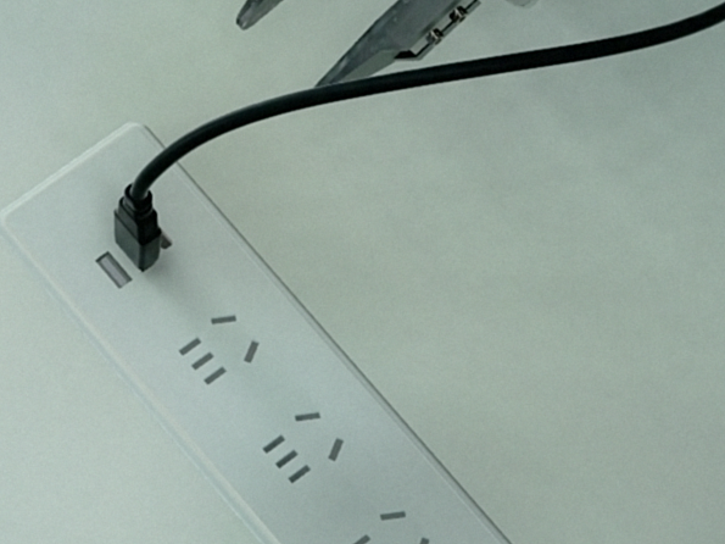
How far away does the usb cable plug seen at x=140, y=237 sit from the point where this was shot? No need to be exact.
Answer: 1.3 meters
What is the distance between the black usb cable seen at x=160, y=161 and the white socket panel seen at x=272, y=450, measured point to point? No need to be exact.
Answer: 0.1 meters
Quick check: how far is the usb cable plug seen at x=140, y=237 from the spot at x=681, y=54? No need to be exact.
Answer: 0.2 meters
